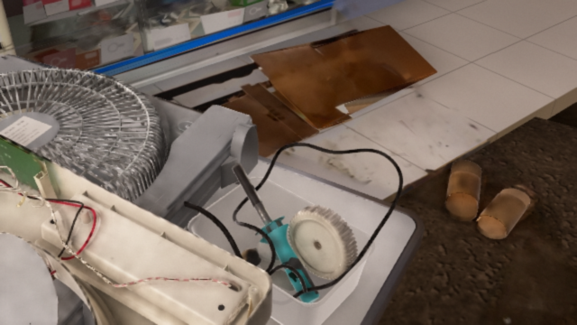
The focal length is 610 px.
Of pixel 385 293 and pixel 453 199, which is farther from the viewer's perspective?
pixel 453 199

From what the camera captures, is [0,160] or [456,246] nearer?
[0,160]

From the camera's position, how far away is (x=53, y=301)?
1.454ft

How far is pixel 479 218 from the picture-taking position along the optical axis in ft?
5.836

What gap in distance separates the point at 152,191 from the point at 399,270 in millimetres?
294

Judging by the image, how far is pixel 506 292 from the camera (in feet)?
5.191

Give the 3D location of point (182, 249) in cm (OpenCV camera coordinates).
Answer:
(-9.3, 7.6, 53.2)

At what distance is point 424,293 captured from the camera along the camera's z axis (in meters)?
1.578

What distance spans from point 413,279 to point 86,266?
1.213m

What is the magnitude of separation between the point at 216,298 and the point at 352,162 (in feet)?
4.918

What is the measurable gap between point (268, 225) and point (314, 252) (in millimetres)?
59

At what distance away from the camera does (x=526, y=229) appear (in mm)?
1783

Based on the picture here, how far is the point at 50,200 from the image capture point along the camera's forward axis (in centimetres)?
56.5

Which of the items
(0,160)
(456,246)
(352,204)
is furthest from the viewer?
(456,246)

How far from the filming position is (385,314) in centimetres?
152.6

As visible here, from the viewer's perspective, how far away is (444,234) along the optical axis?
1754 mm

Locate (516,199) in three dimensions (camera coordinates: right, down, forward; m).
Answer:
(0.680, 0.112, 1.819)

